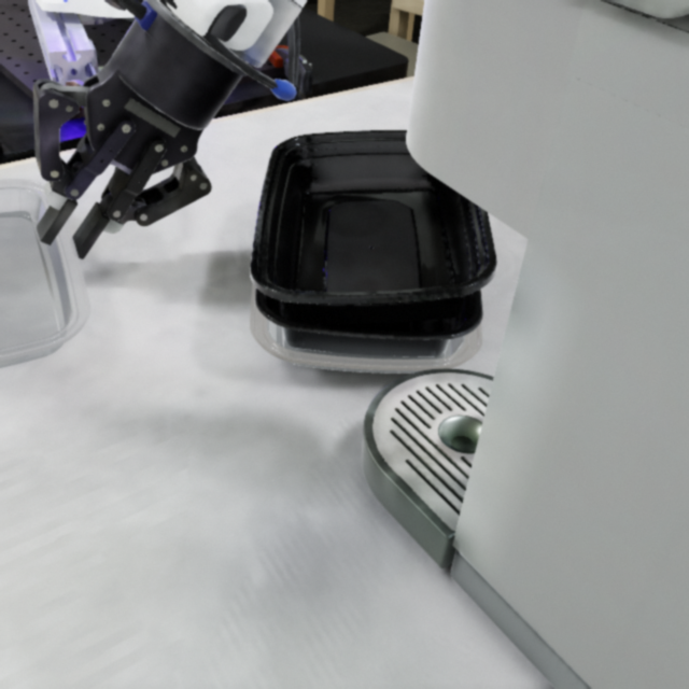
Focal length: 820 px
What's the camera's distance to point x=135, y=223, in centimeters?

64.8cm.

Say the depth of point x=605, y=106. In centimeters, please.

24.2cm.

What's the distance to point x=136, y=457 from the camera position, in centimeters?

45.7cm.

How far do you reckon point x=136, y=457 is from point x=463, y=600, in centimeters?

19.3cm.

